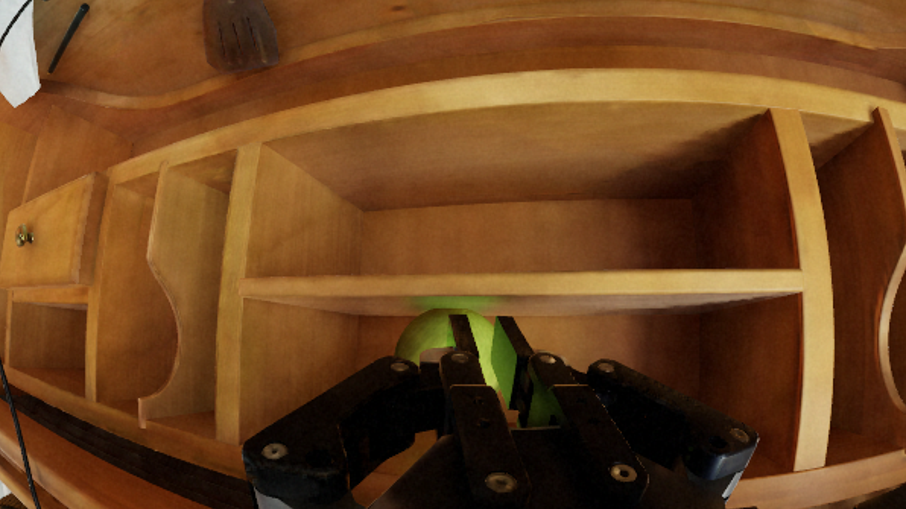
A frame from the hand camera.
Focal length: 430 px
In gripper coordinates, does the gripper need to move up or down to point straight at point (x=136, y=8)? up
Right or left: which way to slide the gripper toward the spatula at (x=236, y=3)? left
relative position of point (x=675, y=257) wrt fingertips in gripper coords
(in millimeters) right 159, up 12, forward 95
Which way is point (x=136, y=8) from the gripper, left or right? left
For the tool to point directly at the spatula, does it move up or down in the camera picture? up
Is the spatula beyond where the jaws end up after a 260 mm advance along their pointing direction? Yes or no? no
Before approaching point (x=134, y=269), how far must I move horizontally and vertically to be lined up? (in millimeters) left 238, up 0
